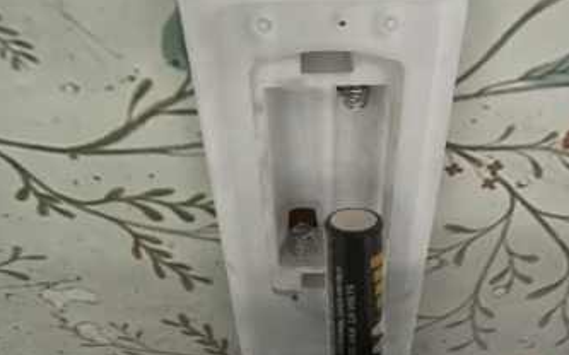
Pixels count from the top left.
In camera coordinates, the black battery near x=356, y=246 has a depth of 8.2 cm.
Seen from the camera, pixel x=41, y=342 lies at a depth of 16.8 cm.
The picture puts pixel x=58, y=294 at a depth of 15.3 cm.
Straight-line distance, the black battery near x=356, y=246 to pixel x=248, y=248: 3.2 cm.
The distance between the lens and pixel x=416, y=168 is 9.2 cm.
